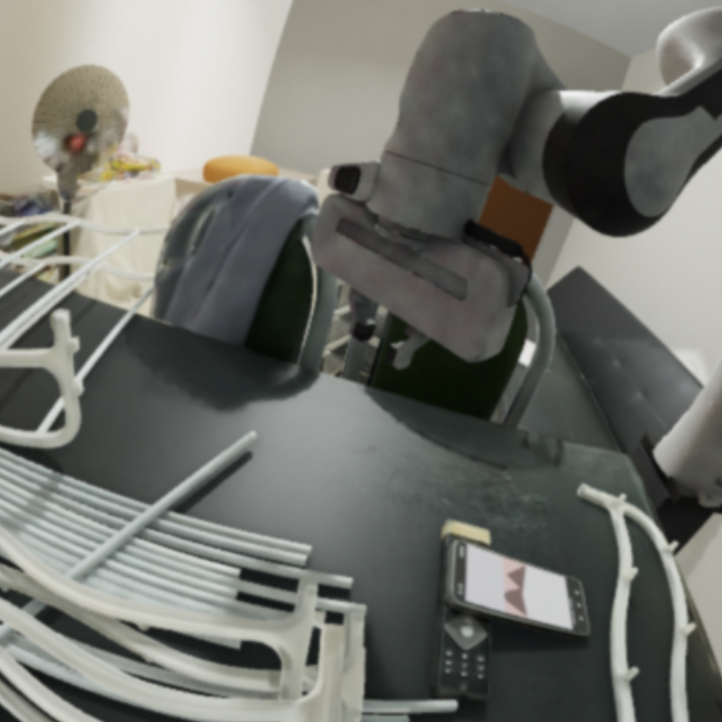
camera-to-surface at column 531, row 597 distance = 33 centimeters
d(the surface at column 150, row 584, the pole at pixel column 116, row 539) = 4 centimeters
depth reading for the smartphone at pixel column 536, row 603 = 32 centimeters
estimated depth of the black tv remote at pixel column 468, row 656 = 27 centimeters
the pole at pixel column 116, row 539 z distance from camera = 29 centimeters
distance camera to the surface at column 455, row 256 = 29 centimeters
